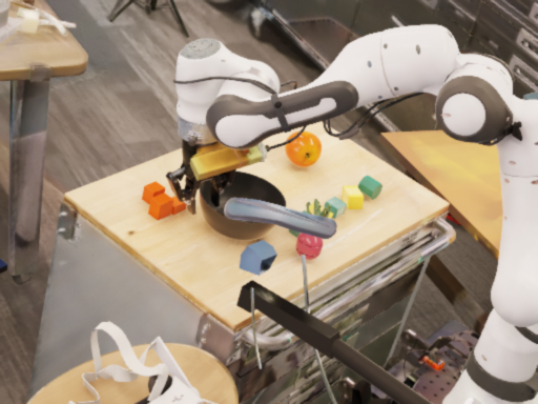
> Of the orange-red block at (166,202) and the white headset, which one is farther from the camera?
orange-red block
> Give me the depth of the green block at (371,192). (in cm) Just the number.
250
> Tell me if the orange-red block at (166,202) would slide into a 13 cm opening without touching the sides. (yes/no)
Yes
> Now find how far the yellow cube at (357,202) is from the white headset at (177,389). (in cm) Just the number.
68
> So how far away from us is the yellow cube at (357,202) in this picture? (in cm) Just the number.
247
